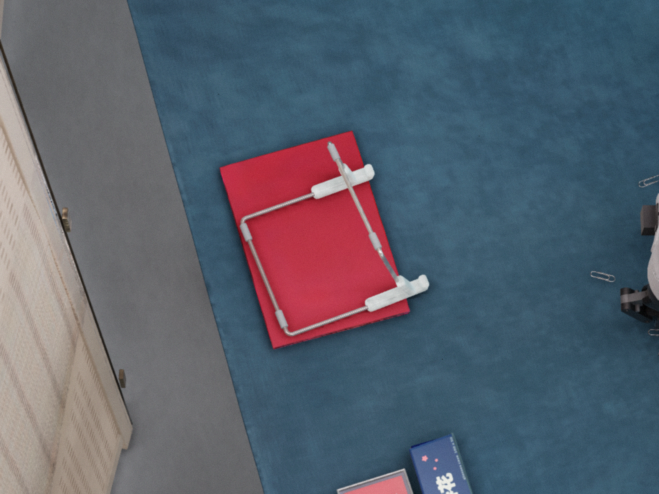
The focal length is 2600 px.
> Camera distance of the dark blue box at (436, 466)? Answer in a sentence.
The dark blue box at (436, 466) sits about 2.79 metres away.
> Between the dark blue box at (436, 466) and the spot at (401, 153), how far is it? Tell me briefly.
About 0.38 metres apart.
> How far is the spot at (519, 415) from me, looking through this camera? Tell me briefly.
Looks like 2.85 metres.
